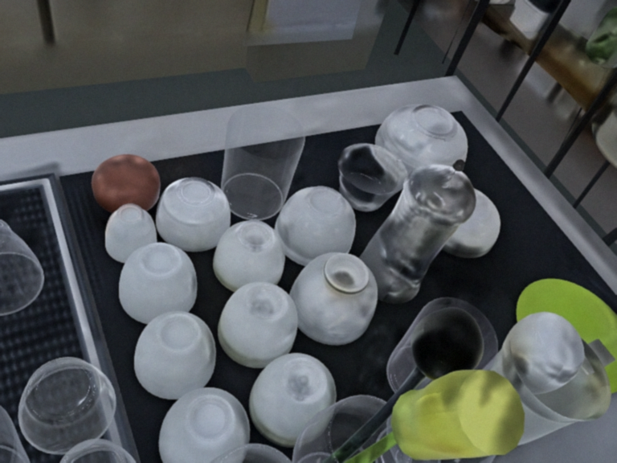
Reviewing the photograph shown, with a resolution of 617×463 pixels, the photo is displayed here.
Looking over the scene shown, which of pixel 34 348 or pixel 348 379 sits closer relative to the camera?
pixel 34 348

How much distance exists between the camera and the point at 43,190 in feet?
1.997

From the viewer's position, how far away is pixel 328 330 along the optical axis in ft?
1.811

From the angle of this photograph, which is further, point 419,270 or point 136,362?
point 419,270

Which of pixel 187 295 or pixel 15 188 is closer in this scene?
pixel 187 295

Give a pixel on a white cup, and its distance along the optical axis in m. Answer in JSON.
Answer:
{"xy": [257, 313], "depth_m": 0.503}

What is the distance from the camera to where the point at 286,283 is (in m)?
0.604

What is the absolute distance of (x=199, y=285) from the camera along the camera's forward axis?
22.77 inches

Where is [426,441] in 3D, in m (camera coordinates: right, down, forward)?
(0.070, 0.124, 0.328)

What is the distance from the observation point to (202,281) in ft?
1.910

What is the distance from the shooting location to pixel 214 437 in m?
0.437

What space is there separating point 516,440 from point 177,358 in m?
0.280

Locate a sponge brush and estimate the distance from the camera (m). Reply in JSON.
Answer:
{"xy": [427, 419], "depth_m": 0.317}

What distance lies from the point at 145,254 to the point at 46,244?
0.126 m

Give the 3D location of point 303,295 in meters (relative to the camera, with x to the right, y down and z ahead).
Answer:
(-0.005, 0.064, 0.554)

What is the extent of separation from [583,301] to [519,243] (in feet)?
0.339

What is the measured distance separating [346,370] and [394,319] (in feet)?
0.287

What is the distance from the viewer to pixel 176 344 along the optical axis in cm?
47.5

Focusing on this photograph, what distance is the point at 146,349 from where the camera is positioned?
477mm
